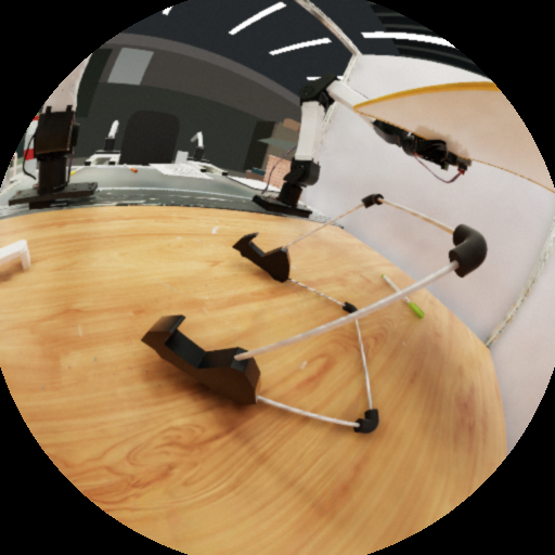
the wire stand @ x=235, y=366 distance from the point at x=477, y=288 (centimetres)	74.6
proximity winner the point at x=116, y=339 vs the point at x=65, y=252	point at x=116, y=339
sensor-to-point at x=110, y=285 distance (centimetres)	13.6
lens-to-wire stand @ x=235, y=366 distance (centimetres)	8.8
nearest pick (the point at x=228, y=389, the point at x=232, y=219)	point at x=228, y=389
